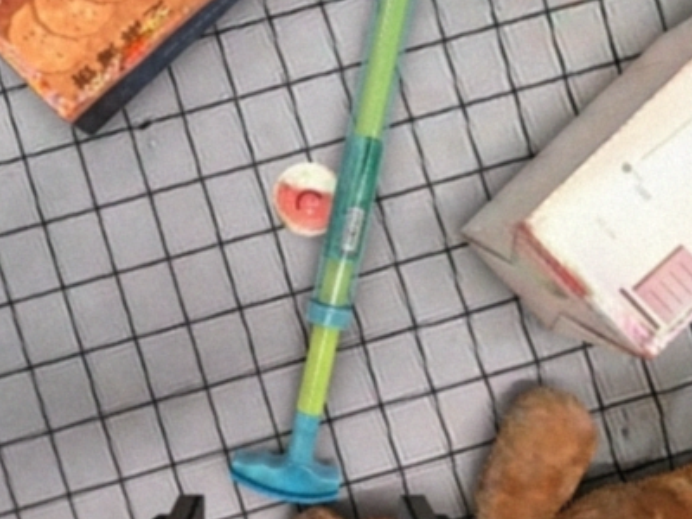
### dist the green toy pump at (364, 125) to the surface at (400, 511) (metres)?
A string stretched from the green toy pump at (364, 125) to the surface at (400, 511) would measure 0.216 m.

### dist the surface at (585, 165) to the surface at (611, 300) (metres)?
A string stretched from the surface at (585, 165) to the surface at (611, 300) would measure 0.071 m.

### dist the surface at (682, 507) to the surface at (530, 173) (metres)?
A string stretched from the surface at (682, 507) to the surface at (530, 173) would measure 0.224 m.

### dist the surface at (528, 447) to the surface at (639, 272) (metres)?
A string stretched from the surface at (528, 447) to the surface at (639, 272) would measure 0.126 m.

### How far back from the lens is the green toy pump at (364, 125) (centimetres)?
The camera sees the green toy pump at (364, 125) at a depth of 28.0 cm.

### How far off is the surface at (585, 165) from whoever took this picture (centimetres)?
The distance from the camera to the surface at (585, 165) is 24.0 cm.

